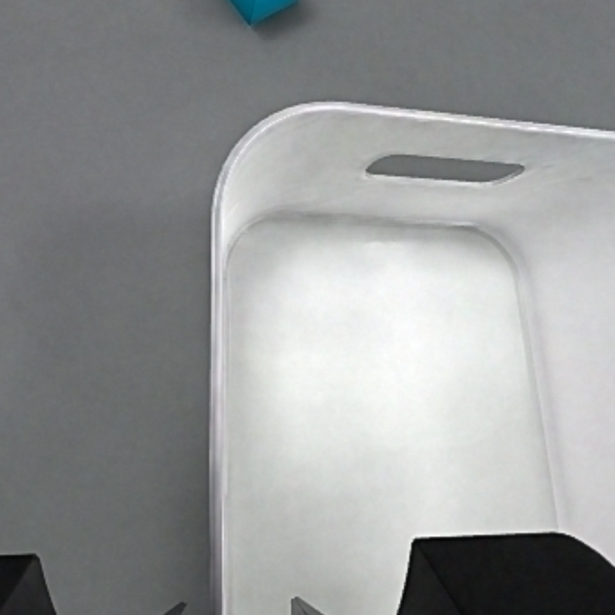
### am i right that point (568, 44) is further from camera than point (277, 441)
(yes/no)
yes

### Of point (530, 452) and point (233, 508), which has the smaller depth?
point (233, 508)

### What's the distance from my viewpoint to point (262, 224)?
roughly 194 mm

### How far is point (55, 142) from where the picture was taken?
roughly 157 mm

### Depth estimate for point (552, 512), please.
roughly 246 mm

